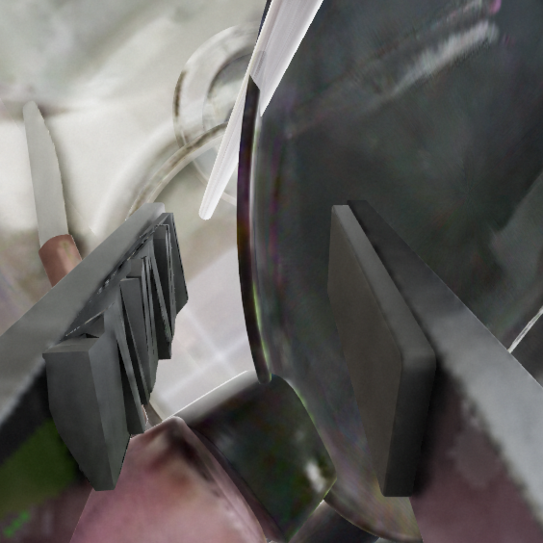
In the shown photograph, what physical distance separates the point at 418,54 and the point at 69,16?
0.17m

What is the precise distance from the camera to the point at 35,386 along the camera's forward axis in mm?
36

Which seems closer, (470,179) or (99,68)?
(470,179)

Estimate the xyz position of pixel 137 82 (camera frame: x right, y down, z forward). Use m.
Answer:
(-0.068, -0.095, 0.209)

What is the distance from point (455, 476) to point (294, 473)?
66 mm

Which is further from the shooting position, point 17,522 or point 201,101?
point 201,101

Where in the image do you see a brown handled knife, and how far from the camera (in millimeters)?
[49, 198], 188 millimeters

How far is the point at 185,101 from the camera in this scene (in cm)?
21.6

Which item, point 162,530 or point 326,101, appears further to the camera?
point 326,101

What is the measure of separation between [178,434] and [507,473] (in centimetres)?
5.9

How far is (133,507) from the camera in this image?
2.78 inches

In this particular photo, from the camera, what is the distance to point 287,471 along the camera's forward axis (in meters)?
0.09

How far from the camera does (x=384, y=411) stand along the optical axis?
0.149 ft

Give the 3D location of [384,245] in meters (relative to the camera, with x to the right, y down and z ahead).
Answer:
(0.016, -0.004, 0.061)

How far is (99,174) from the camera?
0.20 metres

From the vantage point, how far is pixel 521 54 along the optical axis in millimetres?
172

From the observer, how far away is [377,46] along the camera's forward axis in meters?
0.14

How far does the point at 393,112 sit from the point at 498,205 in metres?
0.07
